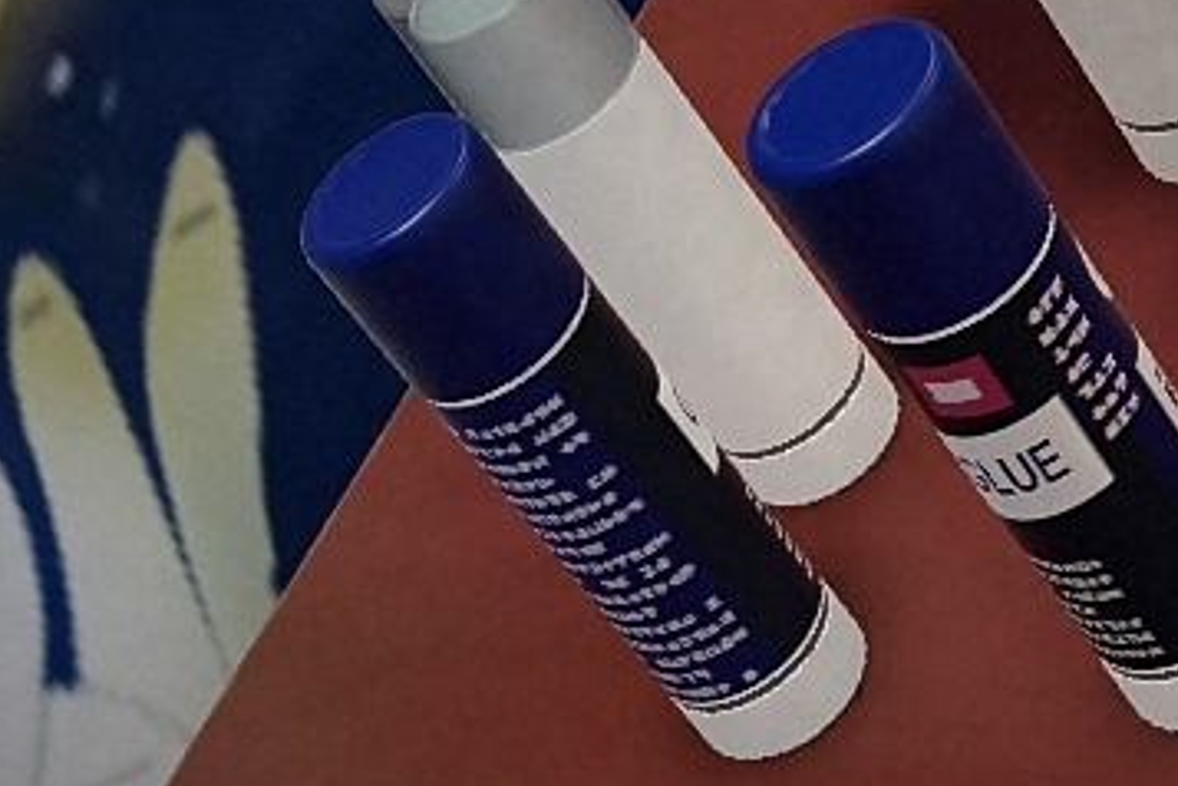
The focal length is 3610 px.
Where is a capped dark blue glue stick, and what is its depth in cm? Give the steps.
Location: (595, 391)
Edge pixels: (584, 592), (739, 472)
Size in the image = sqrt((739 - 584)^2 + (592 - 472)^2) = 196 px
Actual size: about 2.4 cm
Depth = focal length * actual size / size in the image = 3610 * 2.4 / 196 = 44.2 cm
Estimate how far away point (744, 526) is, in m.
0.448
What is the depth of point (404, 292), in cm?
41.4
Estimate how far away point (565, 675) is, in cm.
50.0
